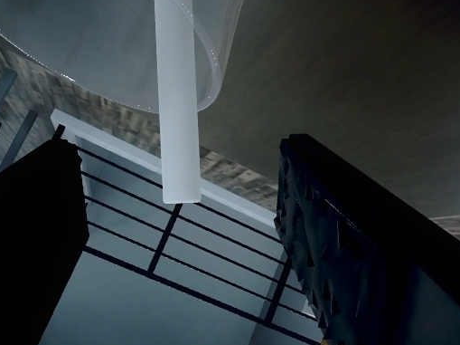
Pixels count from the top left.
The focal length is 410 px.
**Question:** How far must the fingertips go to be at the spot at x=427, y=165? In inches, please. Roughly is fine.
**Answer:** Looks like 11 inches.

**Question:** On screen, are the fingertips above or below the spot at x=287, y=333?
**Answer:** The fingertips appear above the spot at x=287, y=333 in the photo.

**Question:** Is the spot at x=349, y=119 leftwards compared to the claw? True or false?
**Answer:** false

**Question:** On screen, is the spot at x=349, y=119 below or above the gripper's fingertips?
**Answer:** The spot at x=349, y=119 appears above the gripper's fingertips in the frame.

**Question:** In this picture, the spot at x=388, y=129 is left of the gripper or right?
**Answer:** Pretty sure it's right.

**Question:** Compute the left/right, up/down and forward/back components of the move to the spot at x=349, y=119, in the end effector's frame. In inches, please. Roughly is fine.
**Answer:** Move 5 inches to the right, 1 inch down and 8 inches forward.

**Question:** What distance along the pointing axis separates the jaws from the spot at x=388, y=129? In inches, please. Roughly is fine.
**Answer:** 8 inches or so.

